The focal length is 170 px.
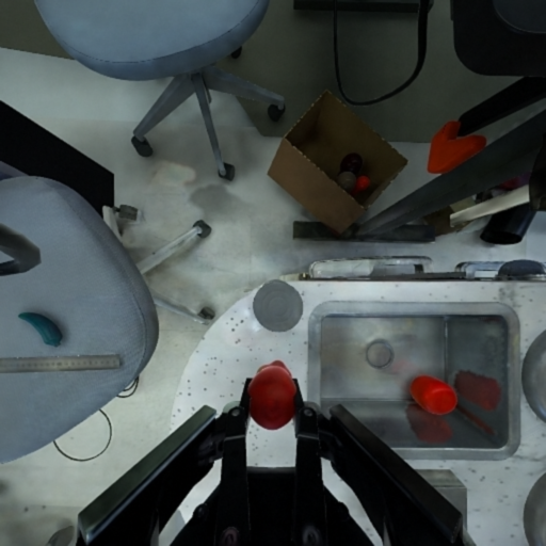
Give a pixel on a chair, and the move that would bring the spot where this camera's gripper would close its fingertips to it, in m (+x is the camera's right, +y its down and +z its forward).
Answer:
[45,406], offset (-0.387, 0.126, 0.140)

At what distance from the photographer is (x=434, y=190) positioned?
37.6 centimetres

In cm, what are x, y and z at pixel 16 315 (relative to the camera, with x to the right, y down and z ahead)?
(-43.5, 7.2, 29.4)

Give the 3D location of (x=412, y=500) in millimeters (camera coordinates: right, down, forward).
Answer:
(53, 87, 67)

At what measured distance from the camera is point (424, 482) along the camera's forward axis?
70mm

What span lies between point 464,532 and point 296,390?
21.6cm

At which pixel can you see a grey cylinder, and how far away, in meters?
(271, 306), 0.146 meters

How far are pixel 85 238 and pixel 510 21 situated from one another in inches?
18.91

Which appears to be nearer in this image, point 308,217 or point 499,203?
point 499,203

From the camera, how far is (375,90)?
2.545 feet

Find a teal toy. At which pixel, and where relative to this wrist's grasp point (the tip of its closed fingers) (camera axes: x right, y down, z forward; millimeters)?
(51, 333), offset (-359, -4, 126)

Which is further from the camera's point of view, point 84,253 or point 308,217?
point 308,217

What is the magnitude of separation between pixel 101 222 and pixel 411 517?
48.9 centimetres

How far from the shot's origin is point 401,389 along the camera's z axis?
27.2cm

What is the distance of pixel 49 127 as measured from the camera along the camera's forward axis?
0.772 meters

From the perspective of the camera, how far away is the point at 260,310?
0.481ft

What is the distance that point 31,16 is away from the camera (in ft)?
2.541

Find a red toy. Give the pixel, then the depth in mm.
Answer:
(278, 390), 127 mm

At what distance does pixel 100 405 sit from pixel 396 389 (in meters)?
0.512

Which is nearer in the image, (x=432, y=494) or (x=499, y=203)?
(x=432, y=494)

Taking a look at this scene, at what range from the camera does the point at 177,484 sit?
82 mm
